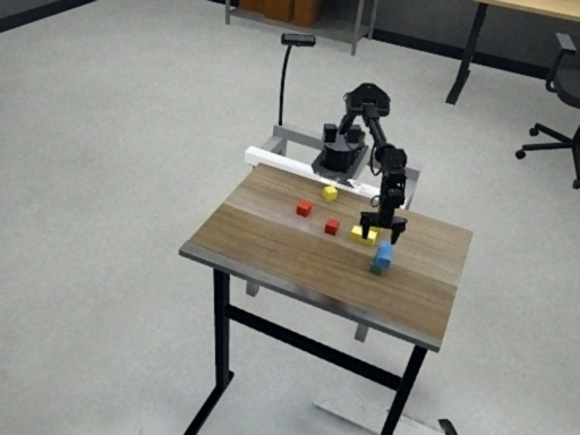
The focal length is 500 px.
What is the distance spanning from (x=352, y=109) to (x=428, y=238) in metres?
0.389

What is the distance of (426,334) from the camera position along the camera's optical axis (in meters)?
1.045

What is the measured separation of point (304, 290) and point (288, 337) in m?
0.320

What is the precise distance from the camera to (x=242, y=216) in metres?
1.302

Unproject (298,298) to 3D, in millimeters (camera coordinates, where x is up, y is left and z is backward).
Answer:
(-179, -19, -1109)

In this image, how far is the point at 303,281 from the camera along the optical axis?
1.141 m

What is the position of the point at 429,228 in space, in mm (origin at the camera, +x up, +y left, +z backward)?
(-28, -370, -1328)

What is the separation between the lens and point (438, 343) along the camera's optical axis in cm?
102.9

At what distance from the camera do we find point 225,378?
1.672 m

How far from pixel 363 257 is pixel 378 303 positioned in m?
0.144

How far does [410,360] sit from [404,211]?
39.9 centimetres

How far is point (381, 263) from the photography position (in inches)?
45.26

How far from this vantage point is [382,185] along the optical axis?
1.040 m

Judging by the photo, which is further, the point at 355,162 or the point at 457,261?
the point at 355,162

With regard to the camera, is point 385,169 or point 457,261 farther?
point 457,261

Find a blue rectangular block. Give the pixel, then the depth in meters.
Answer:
[383, 255], 1.148 meters

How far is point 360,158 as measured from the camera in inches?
62.14

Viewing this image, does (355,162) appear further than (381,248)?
Yes
